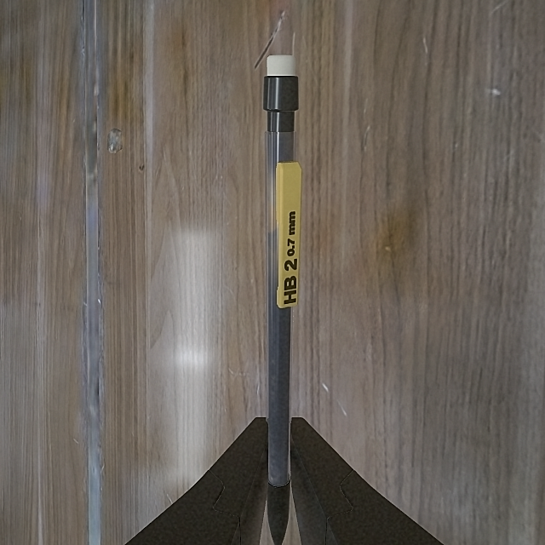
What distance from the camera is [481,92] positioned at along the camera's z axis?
0.230 m

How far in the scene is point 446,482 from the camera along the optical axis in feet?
0.806

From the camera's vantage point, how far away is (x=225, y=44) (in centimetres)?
32.5

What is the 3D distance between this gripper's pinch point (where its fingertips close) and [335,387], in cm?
14.8

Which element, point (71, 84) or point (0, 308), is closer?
point (71, 84)

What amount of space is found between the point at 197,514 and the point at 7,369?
0.531 metres

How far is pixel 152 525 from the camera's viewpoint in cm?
8.2

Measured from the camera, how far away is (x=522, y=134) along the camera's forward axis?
0.723 feet

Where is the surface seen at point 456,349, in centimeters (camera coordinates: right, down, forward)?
(9.6, 4.0, 24.1)

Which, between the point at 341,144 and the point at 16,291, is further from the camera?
the point at 16,291

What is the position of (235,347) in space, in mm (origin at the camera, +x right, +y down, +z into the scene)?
(-26, 53, 328)

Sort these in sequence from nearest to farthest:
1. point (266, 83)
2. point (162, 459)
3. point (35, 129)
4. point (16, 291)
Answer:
point (266, 83) → point (162, 459) → point (35, 129) → point (16, 291)

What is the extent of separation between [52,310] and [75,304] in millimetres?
42

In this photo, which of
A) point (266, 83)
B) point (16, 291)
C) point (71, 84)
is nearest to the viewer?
point (266, 83)

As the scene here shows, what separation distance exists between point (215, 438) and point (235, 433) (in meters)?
0.021

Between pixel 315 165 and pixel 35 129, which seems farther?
pixel 35 129

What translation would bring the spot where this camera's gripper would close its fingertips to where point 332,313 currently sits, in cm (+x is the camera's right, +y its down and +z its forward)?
(3.4, -2.2, 14.2)

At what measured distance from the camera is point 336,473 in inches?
4.02

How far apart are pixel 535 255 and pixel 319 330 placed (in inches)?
4.93

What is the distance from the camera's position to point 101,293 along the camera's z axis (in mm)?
418

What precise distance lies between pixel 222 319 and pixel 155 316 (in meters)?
0.073

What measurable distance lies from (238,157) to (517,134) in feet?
0.570

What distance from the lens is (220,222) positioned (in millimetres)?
333

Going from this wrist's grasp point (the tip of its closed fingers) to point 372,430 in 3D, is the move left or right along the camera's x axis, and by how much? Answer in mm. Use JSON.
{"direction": "right", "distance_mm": 55}

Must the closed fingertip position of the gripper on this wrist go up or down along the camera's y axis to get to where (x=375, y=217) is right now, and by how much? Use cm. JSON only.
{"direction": "up", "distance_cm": 7.8}

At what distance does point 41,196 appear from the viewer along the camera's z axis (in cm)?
47.4

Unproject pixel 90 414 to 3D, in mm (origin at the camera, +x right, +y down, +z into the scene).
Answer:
(-170, 133, 434)
